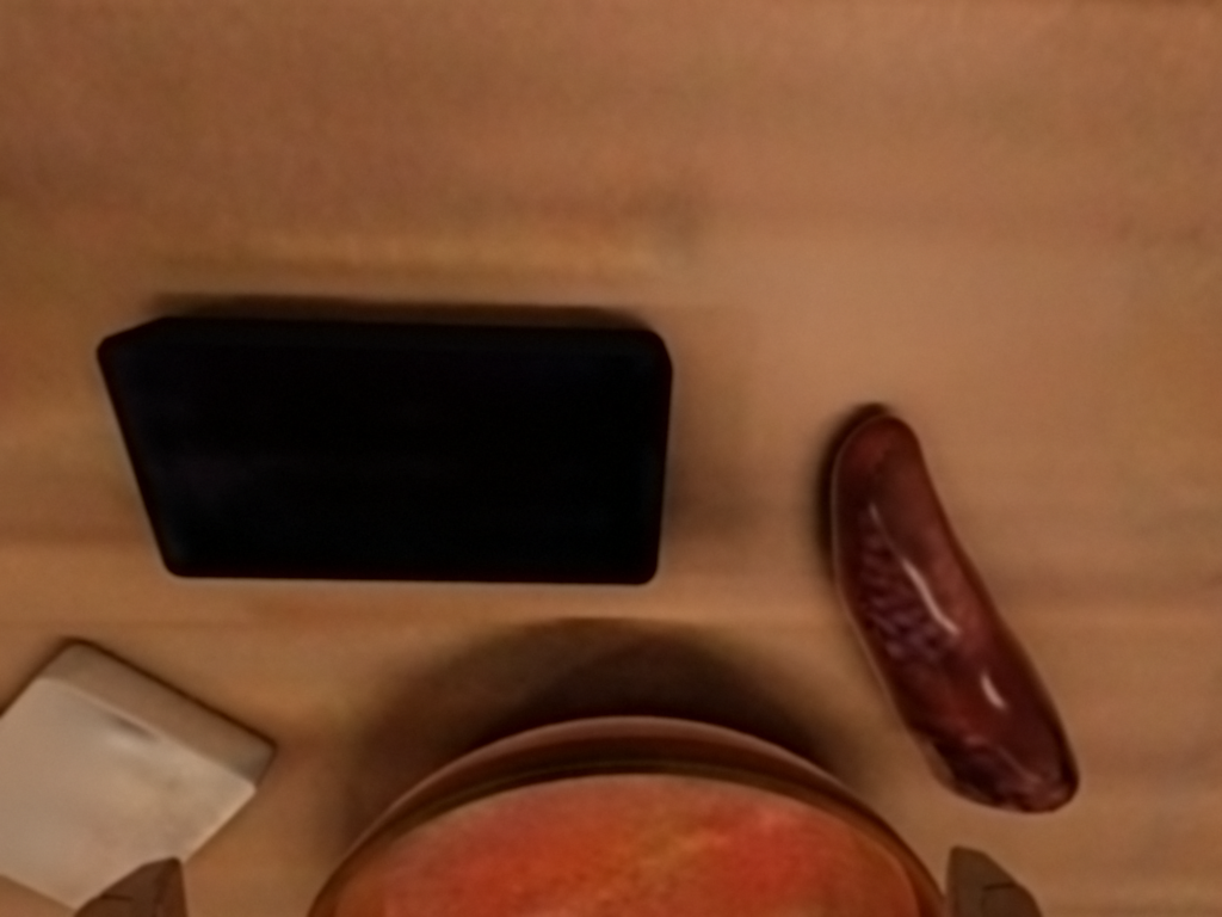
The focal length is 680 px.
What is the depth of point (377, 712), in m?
0.23
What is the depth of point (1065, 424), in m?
0.19
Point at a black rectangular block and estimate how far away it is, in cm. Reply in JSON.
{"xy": [444, 426], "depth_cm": 16.1}
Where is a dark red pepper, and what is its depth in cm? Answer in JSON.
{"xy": [890, 512], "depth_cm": 17.5}
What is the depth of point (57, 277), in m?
0.17
